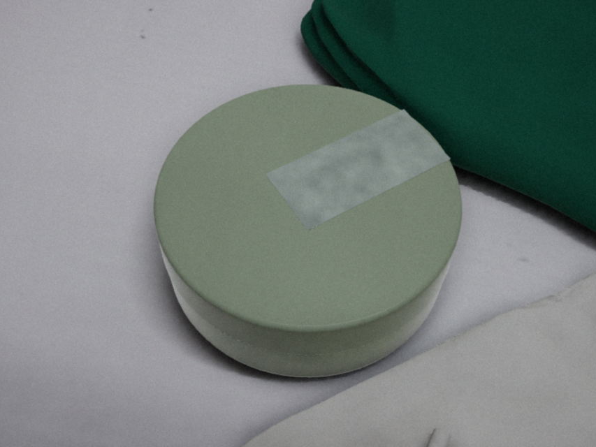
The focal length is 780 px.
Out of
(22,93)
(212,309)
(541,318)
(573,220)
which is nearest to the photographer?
(212,309)

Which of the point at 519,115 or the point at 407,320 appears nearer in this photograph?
the point at 407,320

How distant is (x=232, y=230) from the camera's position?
0.185 metres

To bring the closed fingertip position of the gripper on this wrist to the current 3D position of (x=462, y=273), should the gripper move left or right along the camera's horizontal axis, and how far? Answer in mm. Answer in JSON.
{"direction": "right", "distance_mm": 42}

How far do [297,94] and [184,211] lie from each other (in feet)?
0.156

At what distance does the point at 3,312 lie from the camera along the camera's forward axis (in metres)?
0.205

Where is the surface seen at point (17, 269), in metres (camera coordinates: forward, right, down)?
(0.213, -0.077, 0.013)

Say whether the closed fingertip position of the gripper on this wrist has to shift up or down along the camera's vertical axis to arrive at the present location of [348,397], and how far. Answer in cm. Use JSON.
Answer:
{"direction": "down", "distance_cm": 2.6}

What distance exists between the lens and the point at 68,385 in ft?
0.635

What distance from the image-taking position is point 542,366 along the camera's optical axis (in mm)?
191

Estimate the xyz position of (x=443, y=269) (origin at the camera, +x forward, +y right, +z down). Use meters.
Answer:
(0.181, 0.033, 0.011)

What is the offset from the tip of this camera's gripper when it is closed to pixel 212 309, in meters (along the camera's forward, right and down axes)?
(0.079, -0.022, 0.004)

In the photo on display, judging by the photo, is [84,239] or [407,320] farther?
[84,239]

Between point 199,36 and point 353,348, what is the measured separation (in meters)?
0.135

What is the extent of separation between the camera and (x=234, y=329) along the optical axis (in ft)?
0.587

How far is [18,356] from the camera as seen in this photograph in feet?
0.649

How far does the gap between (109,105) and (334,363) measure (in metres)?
0.116

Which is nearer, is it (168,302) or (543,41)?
(168,302)

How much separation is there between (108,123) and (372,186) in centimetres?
9.5

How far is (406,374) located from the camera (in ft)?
0.621

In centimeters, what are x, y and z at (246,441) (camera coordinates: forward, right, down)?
(18.6, -1.2, 5.2)

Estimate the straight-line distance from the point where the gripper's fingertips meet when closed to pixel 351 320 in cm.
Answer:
7.5

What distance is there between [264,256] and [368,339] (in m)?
0.031

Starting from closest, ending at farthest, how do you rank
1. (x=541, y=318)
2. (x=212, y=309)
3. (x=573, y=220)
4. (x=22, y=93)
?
(x=212, y=309)
(x=541, y=318)
(x=573, y=220)
(x=22, y=93)

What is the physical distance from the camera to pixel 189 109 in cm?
24.7

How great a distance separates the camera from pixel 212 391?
0.193 m

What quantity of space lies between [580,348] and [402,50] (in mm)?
97
